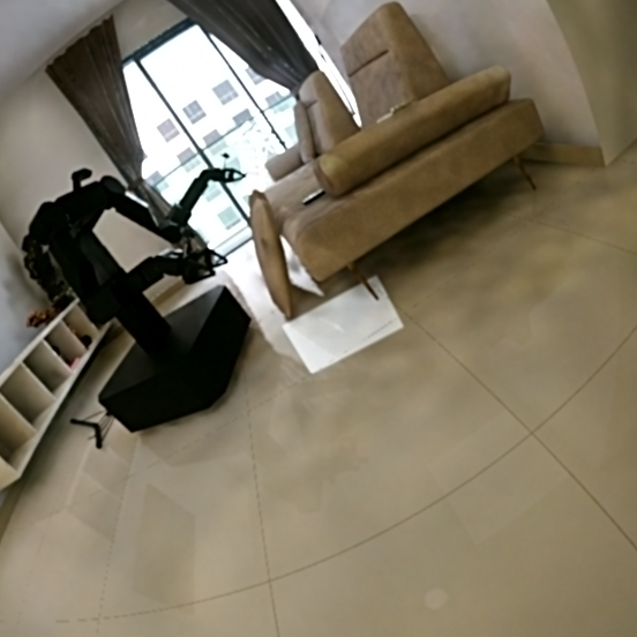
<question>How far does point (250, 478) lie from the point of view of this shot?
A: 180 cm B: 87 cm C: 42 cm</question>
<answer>B: 87 cm</answer>
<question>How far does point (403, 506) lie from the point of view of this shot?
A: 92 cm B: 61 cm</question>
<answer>B: 61 cm</answer>
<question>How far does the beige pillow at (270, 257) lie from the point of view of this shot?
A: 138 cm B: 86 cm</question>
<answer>A: 138 cm</answer>
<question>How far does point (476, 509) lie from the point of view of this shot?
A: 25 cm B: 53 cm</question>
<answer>B: 53 cm</answer>
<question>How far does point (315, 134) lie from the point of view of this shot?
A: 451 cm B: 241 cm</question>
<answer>B: 241 cm</answer>
